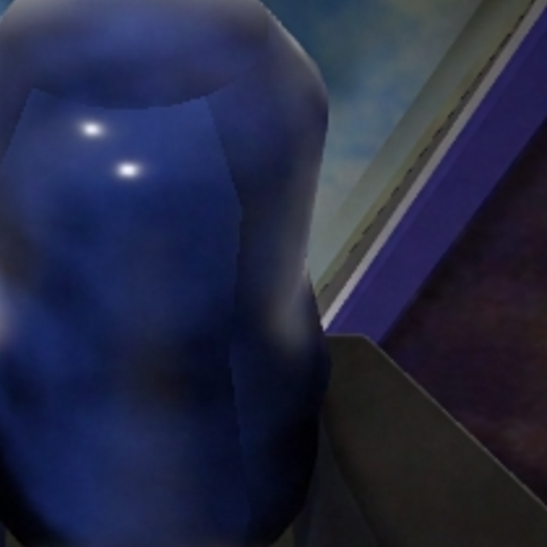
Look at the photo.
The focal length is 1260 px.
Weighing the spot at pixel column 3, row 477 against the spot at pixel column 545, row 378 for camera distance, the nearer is the spot at pixel column 3, row 477.
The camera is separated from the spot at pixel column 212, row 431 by 6 cm.
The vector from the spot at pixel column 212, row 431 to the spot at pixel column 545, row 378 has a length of 11 cm.
